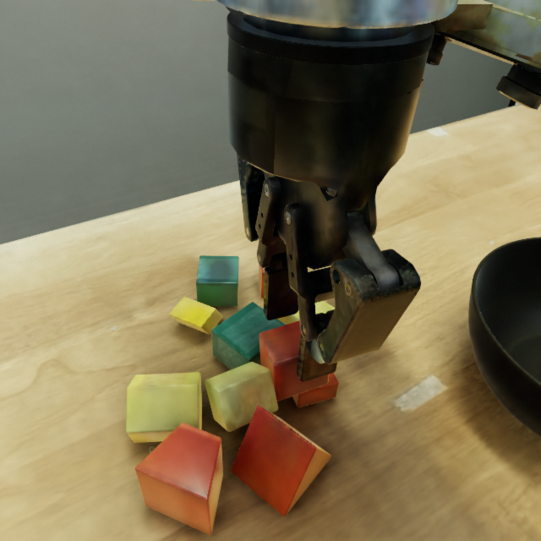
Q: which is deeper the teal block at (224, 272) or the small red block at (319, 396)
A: the teal block
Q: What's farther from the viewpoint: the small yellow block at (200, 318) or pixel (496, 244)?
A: pixel (496, 244)
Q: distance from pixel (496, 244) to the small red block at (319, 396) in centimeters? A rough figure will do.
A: 26 centimeters
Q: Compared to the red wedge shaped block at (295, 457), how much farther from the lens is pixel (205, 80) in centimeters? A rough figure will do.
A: 49 centimeters
